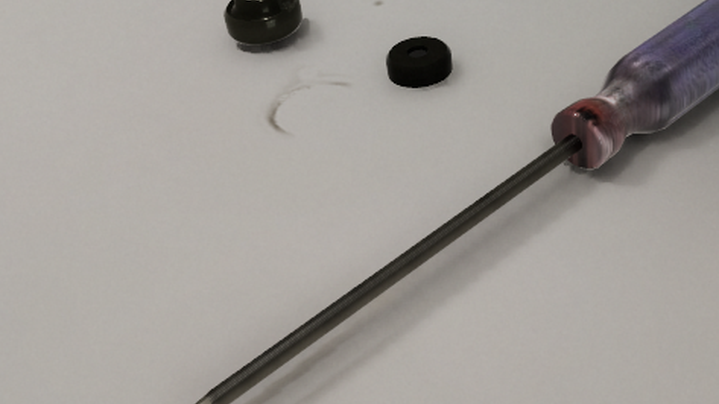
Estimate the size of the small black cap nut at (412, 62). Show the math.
True span ≈ 2.0 cm
Endpoints: (386, 62), (451, 62)
Span in pixels = 451 − 386 = 65 px
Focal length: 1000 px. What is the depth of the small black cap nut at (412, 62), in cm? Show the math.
Depth = focal length × true span ÷ span in pixels = 1000 × 2.0 ÷ 65 = 30.8 cm
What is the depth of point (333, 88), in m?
0.32
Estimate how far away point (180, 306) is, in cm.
25.1
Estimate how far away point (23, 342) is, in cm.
25.2
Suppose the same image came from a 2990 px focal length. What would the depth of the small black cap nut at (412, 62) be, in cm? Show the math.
Depth = focal length × true span ÷ span in pixels = 2990 × 2.0 ÷ 65 = 92.0 cm
